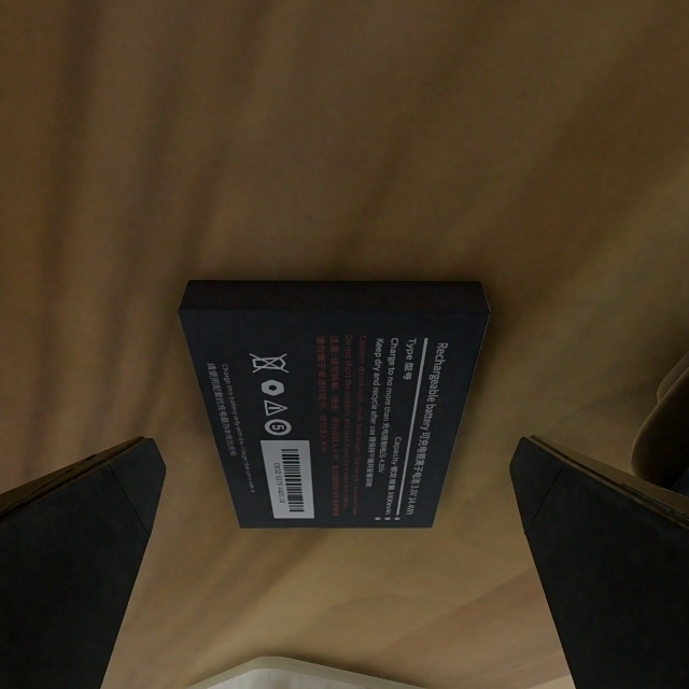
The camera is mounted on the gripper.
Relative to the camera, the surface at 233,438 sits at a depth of 10.5 cm.
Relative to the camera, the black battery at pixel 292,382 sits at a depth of 9.3 cm.
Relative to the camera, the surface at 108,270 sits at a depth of 8.6 cm.
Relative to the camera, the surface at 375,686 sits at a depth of 25.0 cm.
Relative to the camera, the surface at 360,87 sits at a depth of 6.6 cm.
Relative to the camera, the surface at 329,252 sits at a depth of 8.3 cm.
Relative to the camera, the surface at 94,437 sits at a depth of 11.8 cm.
